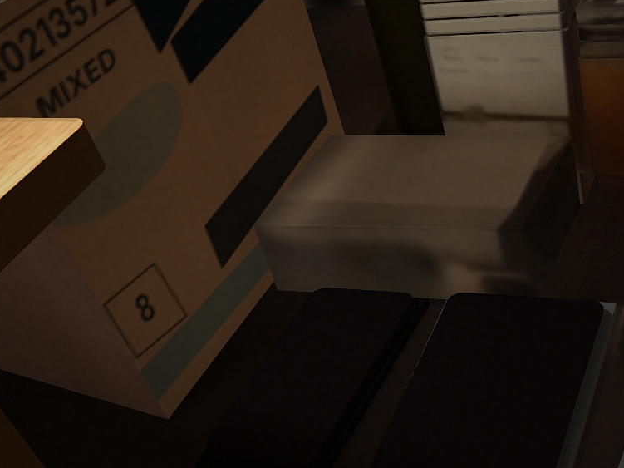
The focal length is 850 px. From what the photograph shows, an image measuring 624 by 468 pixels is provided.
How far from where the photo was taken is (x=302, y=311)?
546 mm

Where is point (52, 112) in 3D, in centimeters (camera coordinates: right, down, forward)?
(-12.9, -6.1, 43.1)

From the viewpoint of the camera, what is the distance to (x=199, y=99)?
521 mm

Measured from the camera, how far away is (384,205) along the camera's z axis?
53.1 cm

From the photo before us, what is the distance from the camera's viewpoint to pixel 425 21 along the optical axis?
536mm

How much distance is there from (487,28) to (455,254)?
14.1 cm

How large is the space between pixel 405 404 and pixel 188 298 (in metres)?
0.154

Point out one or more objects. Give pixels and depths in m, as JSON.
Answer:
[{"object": "pale box", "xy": [448, 196], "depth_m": 0.520}, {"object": "black phone", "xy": [280, 390], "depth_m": 0.496}]

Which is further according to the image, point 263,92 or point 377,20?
point 377,20

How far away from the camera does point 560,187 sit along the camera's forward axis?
0.526m

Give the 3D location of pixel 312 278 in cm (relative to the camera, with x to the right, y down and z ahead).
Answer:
(0.1, 2.9, 56.3)

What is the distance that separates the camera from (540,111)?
538 mm

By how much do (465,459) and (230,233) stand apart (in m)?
0.220

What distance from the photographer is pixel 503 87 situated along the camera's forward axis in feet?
1.768

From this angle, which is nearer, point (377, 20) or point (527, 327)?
point (527, 327)

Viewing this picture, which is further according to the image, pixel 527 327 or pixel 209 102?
pixel 209 102

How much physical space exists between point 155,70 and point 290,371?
0.191 metres

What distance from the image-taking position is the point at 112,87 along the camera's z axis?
462 mm
